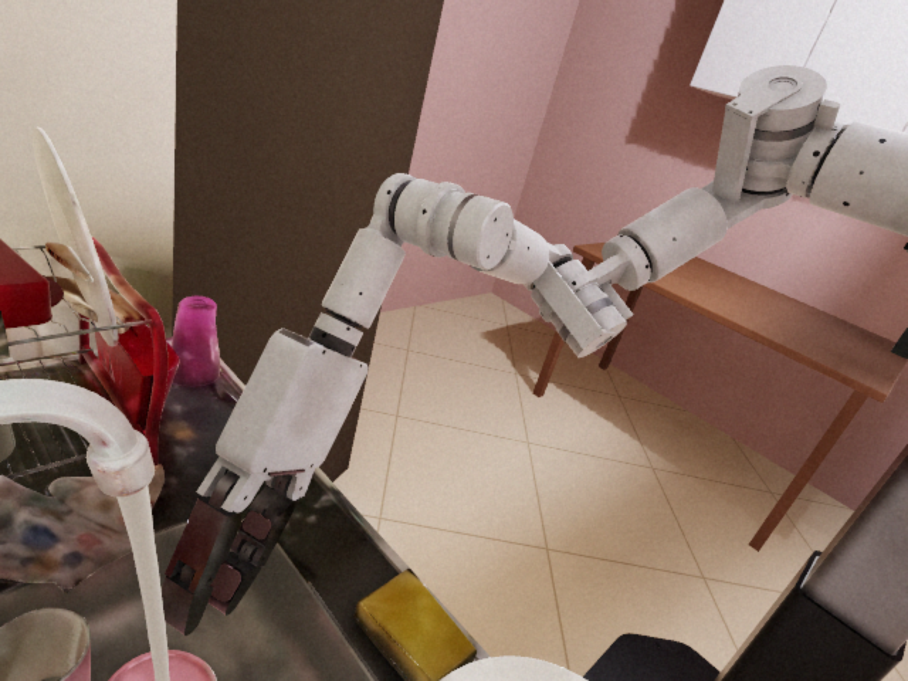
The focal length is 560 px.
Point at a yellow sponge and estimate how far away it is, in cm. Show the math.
Position in the image: (396, 607)
Opposite edges: (378, 589), (448, 675)
Size in the image = √((448 - 378)² + (675 - 589)²) = 111 px
Real size ≈ 11.3 cm
Distance = focal length × real size / size in the image = 560 × 11.3 / 111 = 57.0 cm
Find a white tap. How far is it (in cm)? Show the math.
Position in the image: (115, 443)
Opposite edges: (6, 380), (152, 478)
Size in the image = √((152 - 6)² + (478 - 380)²) = 176 px
Real size ≈ 7.5 cm
Distance = focal length × real size / size in the image = 560 × 7.5 / 176 = 23.9 cm
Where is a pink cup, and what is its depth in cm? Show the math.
Position in the image: (196, 314)
Opposite edges: (195, 296), (195, 385)
Size in the image = 385 - 296 = 89 px
Real size ≈ 13.6 cm
Distance = focal length × real size / size in the image = 560 × 13.6 / 89 = 85.6 cm
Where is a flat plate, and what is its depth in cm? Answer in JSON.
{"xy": [94, 290], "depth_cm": 57.7}
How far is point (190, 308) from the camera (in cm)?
80.9
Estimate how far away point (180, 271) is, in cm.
90.8
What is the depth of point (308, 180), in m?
1.112
